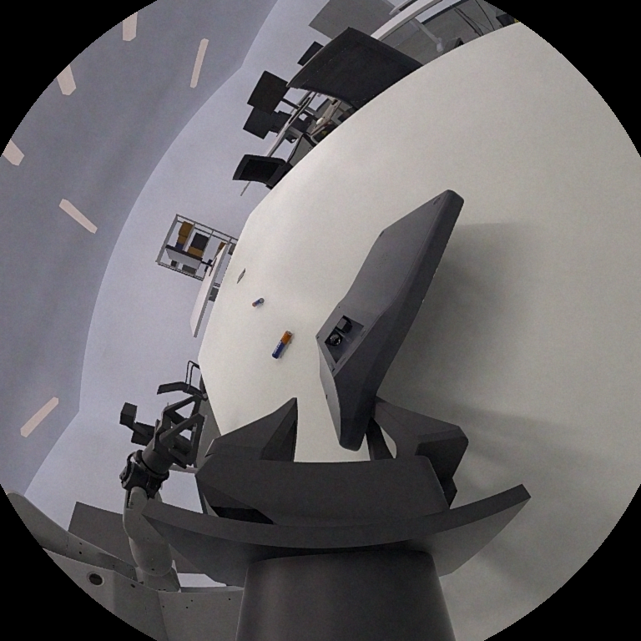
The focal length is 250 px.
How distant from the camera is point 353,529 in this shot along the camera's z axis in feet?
0.14

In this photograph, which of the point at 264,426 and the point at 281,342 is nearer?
the point at 264,426

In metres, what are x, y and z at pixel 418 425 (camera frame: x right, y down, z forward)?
(0.034, 0.037, 0.077)

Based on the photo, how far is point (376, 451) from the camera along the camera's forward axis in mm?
113

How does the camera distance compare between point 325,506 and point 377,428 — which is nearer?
point 325,506

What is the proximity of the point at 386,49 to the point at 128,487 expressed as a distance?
4.047 feet

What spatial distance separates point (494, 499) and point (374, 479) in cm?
3.5

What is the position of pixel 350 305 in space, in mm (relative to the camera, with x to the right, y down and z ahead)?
(21, -11, 178)

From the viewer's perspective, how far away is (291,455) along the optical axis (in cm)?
11.5

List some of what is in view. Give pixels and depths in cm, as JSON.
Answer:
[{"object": "dark grey calculator", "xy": [341, 341], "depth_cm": 17.7}]

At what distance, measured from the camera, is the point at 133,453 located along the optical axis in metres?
0.31

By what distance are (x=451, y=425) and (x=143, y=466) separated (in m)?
0.47

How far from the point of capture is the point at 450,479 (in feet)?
0.23

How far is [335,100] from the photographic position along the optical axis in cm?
113.9

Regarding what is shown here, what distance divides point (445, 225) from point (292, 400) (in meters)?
0.12

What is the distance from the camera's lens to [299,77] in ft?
1.91

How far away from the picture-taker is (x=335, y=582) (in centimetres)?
3.0

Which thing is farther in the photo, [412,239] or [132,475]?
[132,475]
